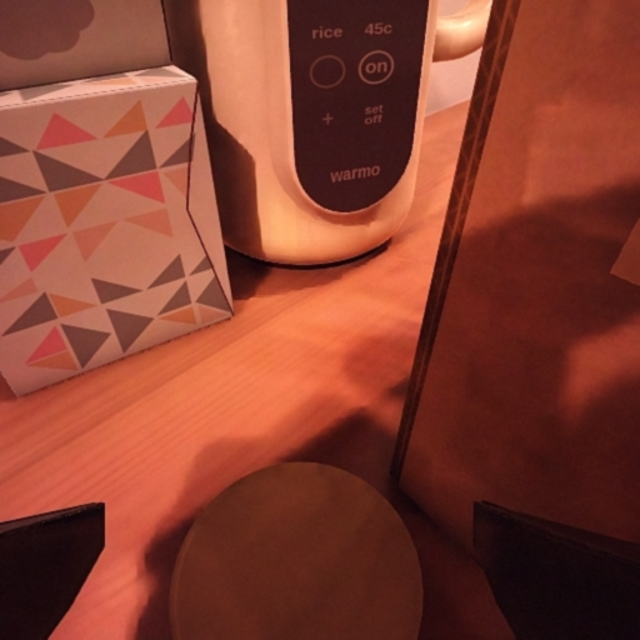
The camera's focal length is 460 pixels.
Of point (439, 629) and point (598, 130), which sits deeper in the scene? point (439, 629)
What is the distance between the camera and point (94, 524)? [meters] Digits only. 0.101
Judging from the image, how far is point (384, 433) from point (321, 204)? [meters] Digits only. 0.120
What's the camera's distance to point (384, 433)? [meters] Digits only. 0.198
